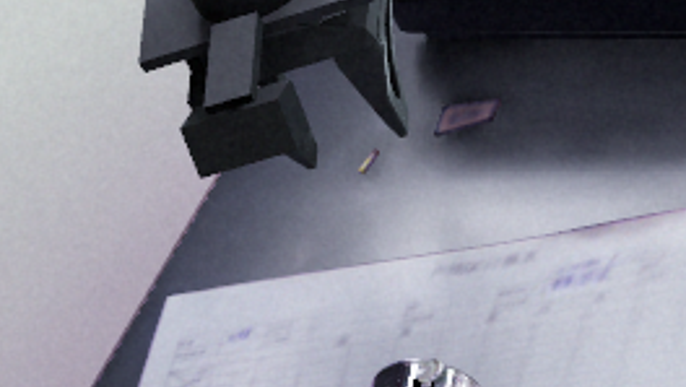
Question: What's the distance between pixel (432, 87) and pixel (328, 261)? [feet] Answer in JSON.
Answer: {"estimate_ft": 0.3}

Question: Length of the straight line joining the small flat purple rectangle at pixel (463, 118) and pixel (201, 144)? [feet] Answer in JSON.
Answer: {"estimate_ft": 0.6}

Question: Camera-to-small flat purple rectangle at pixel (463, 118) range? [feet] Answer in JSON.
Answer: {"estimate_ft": 6.6}

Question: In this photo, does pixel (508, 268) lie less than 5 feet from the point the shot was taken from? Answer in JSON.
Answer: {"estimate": false}

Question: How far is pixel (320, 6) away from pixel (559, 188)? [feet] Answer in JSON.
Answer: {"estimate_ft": 0.5}

